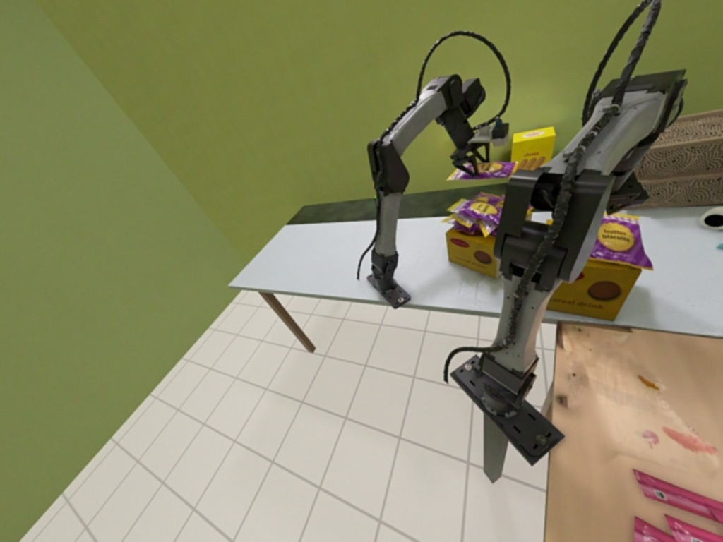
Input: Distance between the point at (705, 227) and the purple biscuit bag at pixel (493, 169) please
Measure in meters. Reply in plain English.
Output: It's about 0.584 meters.
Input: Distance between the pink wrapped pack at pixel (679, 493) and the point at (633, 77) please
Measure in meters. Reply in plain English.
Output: It's about 0.600 meters.
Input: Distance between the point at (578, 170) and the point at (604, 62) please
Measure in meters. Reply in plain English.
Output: It's about 0.337 meters.
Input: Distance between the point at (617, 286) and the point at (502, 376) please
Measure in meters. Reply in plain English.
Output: It's about 0.328 meters.
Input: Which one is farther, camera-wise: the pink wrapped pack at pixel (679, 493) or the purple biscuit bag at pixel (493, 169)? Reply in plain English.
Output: That would be the purple biscuit bag.
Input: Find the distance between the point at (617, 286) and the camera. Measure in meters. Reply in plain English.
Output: 0.519 meters from the camera.
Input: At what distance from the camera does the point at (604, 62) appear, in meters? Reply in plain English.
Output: 0.421 meters, roughly.
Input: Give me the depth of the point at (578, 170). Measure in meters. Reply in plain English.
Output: I'd estimate 0.268 meters.
